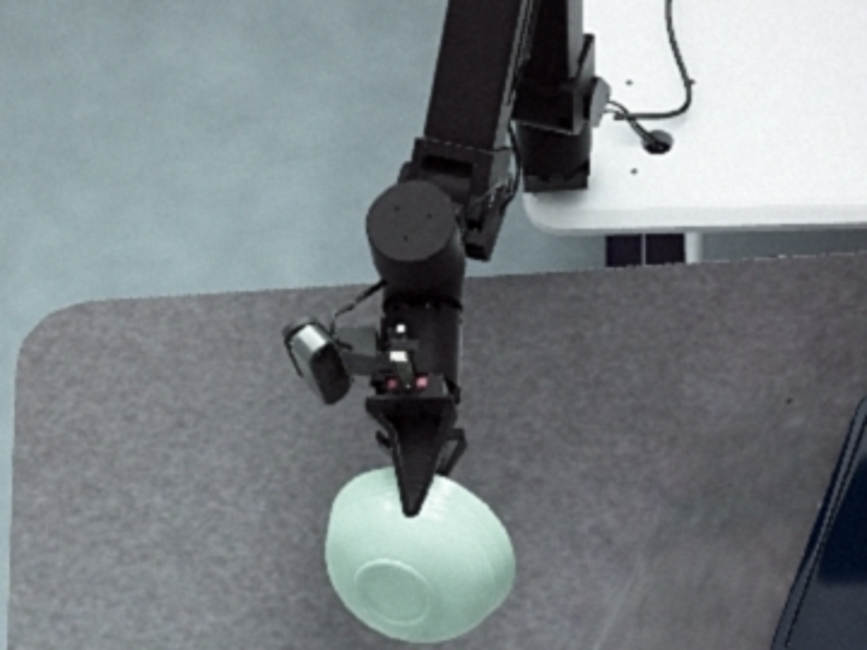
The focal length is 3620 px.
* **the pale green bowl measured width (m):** 0.13
